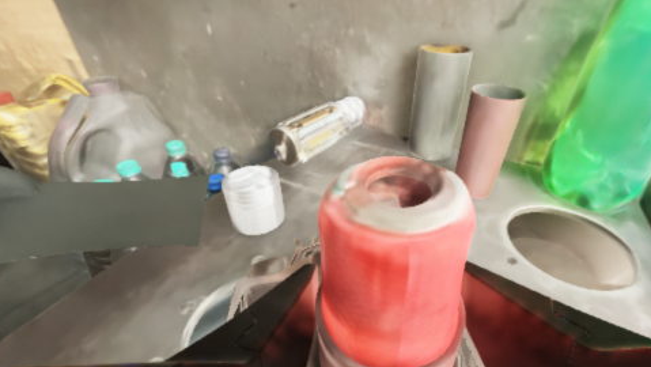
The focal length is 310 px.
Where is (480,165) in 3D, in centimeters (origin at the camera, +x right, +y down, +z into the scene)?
(14.3, -1.6, 26.4)

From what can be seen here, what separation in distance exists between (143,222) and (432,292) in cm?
12.7

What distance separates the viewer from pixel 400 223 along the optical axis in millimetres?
60

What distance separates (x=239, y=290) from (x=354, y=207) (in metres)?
0.088

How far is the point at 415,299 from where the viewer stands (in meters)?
0.062

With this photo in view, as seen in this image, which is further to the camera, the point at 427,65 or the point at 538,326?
the point at 427,65

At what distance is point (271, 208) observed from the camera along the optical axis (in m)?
0.255

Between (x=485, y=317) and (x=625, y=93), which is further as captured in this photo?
(x=625, y=93)

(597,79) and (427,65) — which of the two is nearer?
(597,79)

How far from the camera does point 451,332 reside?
0.080 meters

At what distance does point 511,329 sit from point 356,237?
0.046 m

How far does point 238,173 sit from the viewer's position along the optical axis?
0.867 feet

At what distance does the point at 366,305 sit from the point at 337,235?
1.7 cm

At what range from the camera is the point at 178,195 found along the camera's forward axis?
15.7cm

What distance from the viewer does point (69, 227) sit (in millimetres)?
138

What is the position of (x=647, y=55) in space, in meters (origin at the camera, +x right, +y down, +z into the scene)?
(0.225, -0.089, 0.190)

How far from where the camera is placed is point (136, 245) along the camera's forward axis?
0.130m
